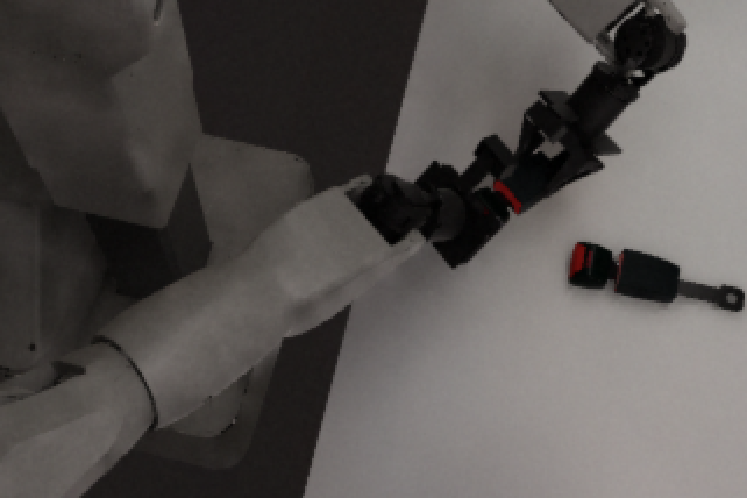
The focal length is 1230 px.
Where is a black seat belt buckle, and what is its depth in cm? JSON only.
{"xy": [641, 280], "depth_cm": 145.6}
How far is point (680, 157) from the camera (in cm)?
158.2
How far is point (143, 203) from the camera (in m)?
1.570
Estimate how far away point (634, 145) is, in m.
1.586
